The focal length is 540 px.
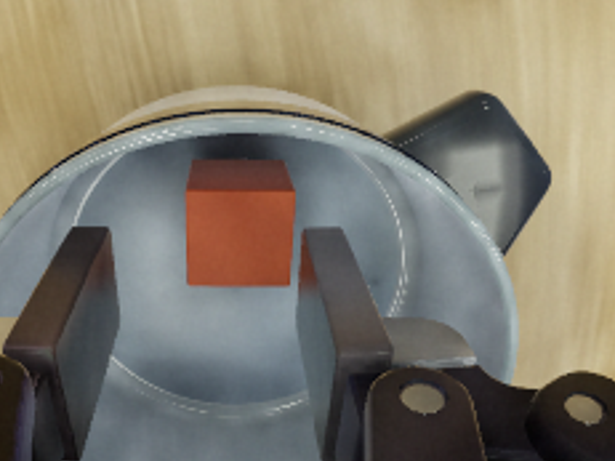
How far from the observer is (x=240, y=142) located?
14.4 centimetres

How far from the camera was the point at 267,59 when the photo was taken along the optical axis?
0.139 meters

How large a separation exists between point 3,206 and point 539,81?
16.7 cm

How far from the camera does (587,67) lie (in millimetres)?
153

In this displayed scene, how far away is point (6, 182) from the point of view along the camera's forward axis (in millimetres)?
141

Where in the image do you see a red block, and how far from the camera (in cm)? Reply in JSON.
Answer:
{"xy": [254, 206], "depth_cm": 12.5}

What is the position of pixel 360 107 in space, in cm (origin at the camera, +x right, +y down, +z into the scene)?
(1.5, -3.4, 14.8)

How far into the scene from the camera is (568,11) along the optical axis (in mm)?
145

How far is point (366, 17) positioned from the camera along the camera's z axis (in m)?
0.138

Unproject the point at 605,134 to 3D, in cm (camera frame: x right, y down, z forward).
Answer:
(10.2, -3.1, 16.3)

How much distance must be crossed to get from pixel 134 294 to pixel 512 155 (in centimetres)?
11.5

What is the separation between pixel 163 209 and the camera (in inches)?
5.85

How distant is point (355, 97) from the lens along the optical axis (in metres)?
0.147

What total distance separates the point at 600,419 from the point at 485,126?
0.061m
